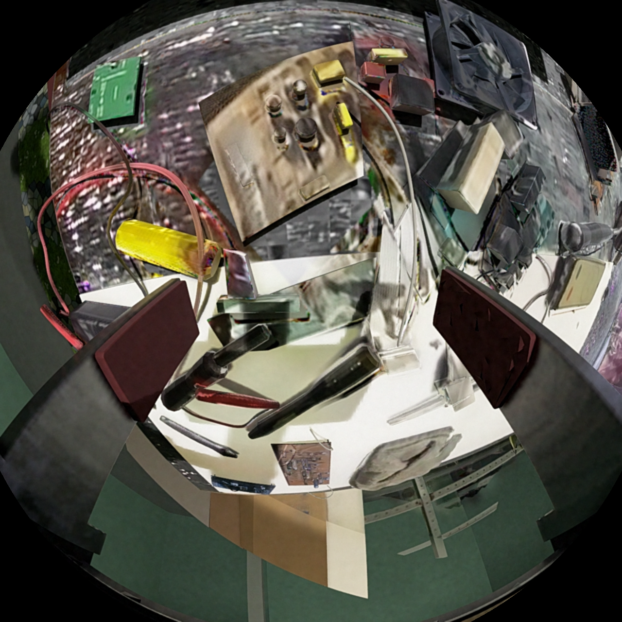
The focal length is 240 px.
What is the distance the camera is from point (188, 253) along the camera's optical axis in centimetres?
11.3

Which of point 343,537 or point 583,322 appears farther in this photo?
point 343,537

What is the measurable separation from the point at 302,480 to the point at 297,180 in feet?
1.211

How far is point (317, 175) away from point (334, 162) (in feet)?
0.038

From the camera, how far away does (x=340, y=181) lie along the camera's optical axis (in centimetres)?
11.5

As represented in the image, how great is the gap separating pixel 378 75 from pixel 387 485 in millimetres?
486

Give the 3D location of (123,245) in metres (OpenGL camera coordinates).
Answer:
(-0.108, 0.038, -0.106)

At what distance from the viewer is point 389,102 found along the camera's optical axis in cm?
9.6

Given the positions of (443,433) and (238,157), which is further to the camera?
(443,433)

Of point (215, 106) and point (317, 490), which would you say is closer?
point (215, 106)

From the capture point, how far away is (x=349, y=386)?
0.174 metres

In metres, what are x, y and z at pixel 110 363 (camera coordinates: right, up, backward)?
(-0.041, -0.011, -0.037)

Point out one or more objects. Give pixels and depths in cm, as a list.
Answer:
- ribbon cables (393, 276): 14.7 cm
- dark tapered handle (365, 361): 16.4 cm
- tan circuit board (278, 165): 10.9 cm
- teal circuit board (445, 202): 12.2 cm
- dark square cooling fan (460, 87): 7.5 cm

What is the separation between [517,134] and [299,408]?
260 mm

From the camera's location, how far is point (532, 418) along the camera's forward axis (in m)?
0.031

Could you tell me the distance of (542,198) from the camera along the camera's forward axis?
0.124 metres

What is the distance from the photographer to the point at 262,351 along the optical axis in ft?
0.574

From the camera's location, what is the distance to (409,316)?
16.6cm
